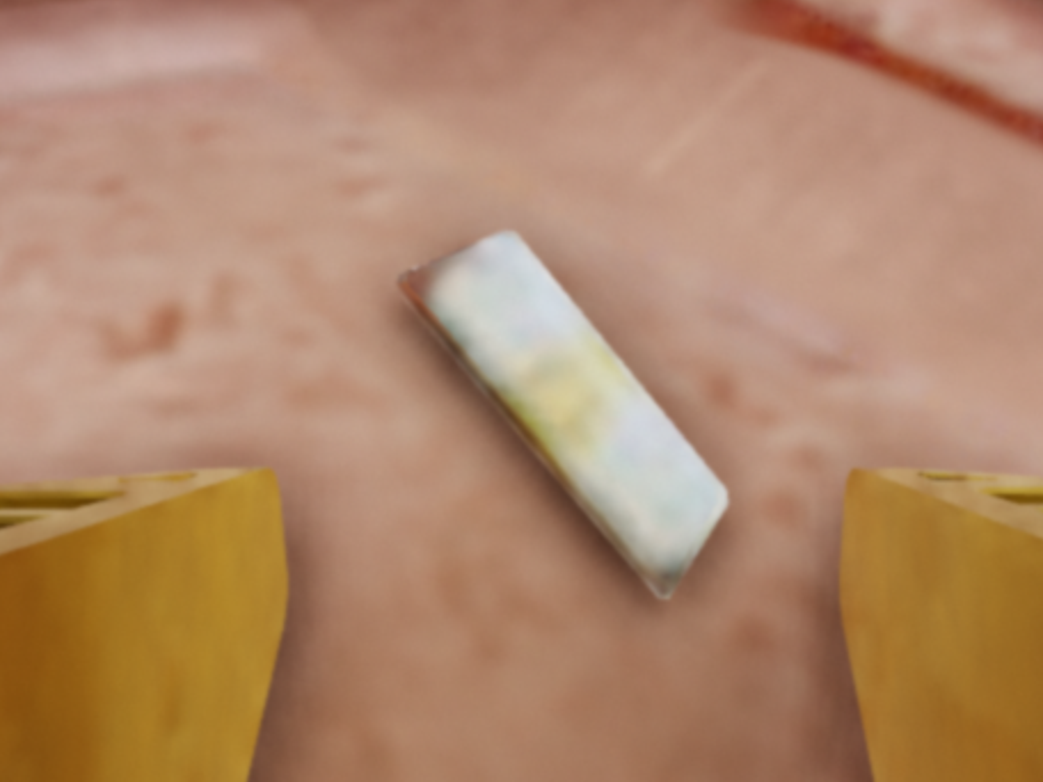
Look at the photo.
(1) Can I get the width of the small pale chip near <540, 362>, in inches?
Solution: 0.5 inches.
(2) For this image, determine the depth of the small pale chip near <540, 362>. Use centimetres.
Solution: 11.2 centimetres.
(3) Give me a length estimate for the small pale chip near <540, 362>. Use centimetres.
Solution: 4.0 centimetres.
